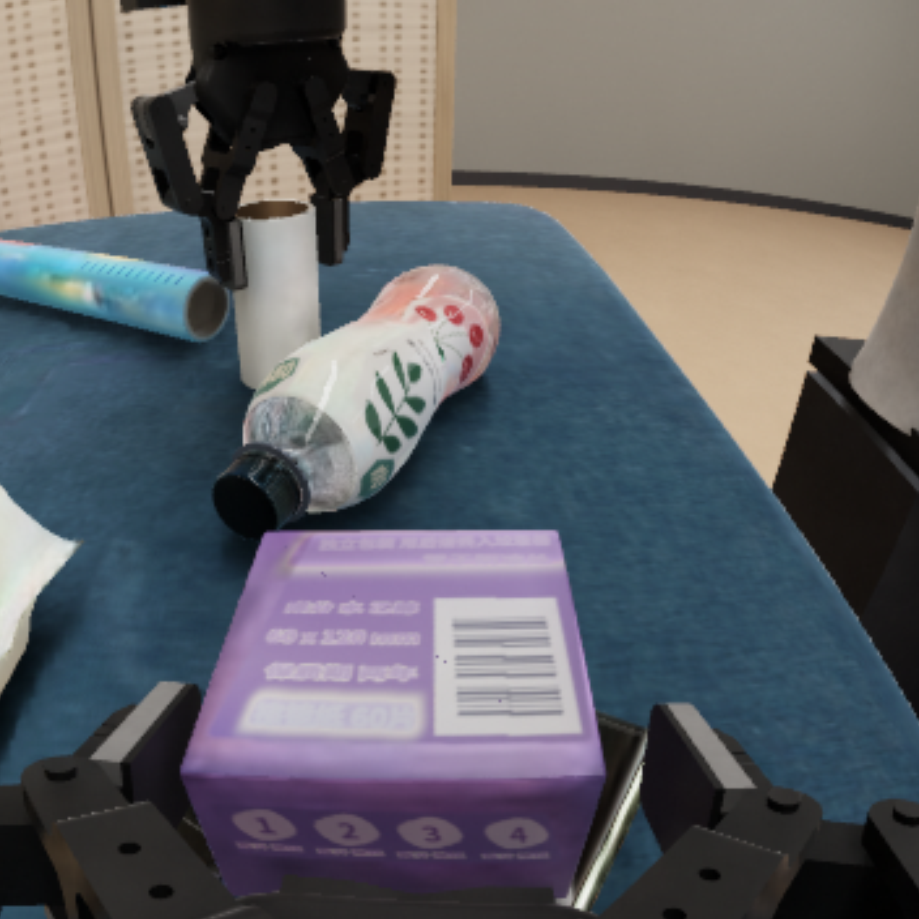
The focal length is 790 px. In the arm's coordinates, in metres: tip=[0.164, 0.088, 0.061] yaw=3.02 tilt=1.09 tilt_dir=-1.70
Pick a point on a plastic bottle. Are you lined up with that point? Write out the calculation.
Plastic bottle: at (432, 327)
Going straight down, the gripper lands at: (421, 779)
Gap right in the image ≈ -0.001 m
Gap up in the image ≈ 0.249 m
Image right, in the arm's axes = (cos(yaw), sin(yaw)) = (cos(3.02), sin(3.02)) = (-0.993, 0.121)
Image up, in the arm's axes = (-sin(yaw), cos(yaw)) = (-0.121, -0.993)
Move = gap right × image right + gap up × image up = -0.001 × (-0.993, 0.121) + 0.249 × (-0.121, -0.993) = (-0.029, -0.247) m
New position = tip + move = (0.164, 0.088) + (-0.029, -0.247) = (0.135, -0.159) m
Distance to move = √((-0.029)² + (-0.247)²) = 0.249 m
Lined up (within 0.02 m)? 0.249 ≥ 0.02, so no
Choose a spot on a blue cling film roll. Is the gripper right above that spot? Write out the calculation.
Blue cling film roll: at (129, 288)
Going straight down, the gripper lands at: (421, 779)
Gap right in the image ≈ -0.193 m
Gap up in the image ≈ 0.359 m
Image right, in the arm's axes = (cos(yaw), sin(yaw)) = (cos(3.02), sin(3.02)) = (-0.993, 0.121)
Image up, in the arm's axes = (-sin(yaw), cos(yaw)) = (-0.121, -0.993)
Move = gap right × image right + gap up × image up = -0.193 × (-0.993, 0.121) + 0.359 × (-0.121, -0.993) = (0.148, -0.380) m
New position = tip + move = (0.164, 0.088) + (0.148, -0.380) = (0.312, -0.292) m
Distance to move = √(0.148² + (-0.380)²) = 0.408 m
Lined up (within 0.02 m)? 0.408 ≥ 0.02, so no
